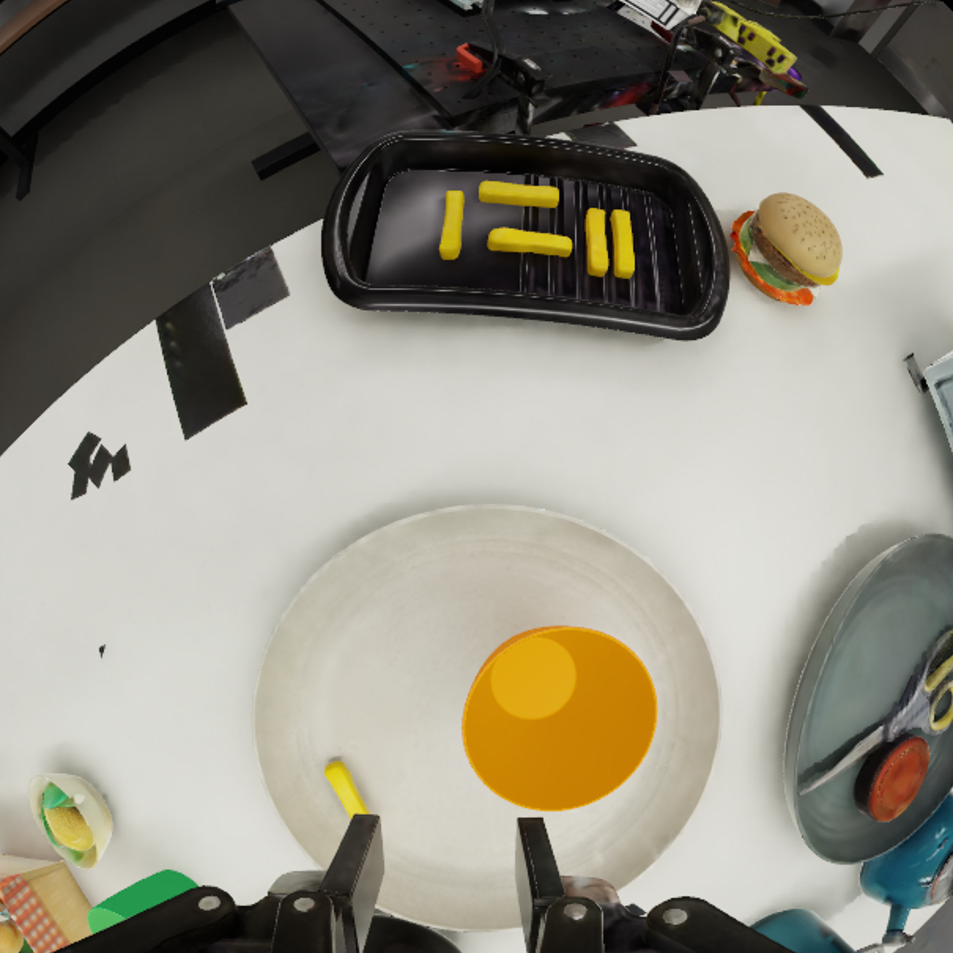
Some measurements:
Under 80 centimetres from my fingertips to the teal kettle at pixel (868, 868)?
Yes.

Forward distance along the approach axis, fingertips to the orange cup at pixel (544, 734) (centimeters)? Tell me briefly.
12.0 centimetres forward.

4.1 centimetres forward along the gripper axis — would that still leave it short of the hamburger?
Yes.

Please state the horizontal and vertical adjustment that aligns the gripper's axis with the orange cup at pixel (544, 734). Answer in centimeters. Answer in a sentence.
Aligning the claw with the orange cup at pixel (544, 734) in the tool frame takes 4.4 centimetres right and 1.3 centimetres down.

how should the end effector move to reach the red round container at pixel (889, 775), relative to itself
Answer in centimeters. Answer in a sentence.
Head 31.4 centimetres right, 9.4 centimetres down and 11.6 centimetres forward.

